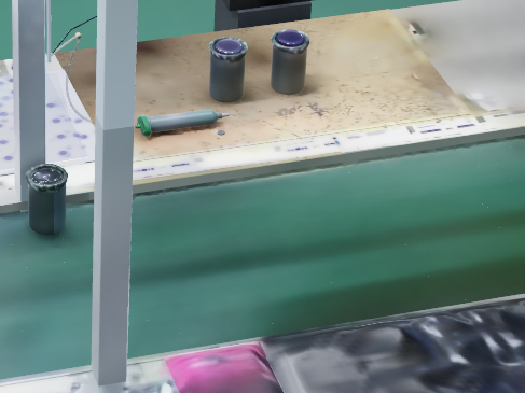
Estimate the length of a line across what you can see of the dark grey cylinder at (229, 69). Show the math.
Real size: about 5.8 cm
Endpoints: (210, 69), (244, 69)
Size in pixels = 244 - 210 = 34 px
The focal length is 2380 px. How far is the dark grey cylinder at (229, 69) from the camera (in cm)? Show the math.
Depth = focal length * real size / size in pixels = 2380 * 5.8 / 34 = 406.0 cm
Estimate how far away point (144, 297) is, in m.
3.646
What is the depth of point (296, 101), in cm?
407.8
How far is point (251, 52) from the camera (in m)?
4.209
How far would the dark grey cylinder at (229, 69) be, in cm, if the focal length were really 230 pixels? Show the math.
Depth = focal length * real size / size in pixels = 230 * 5.8 / 34 = 39.2 cm
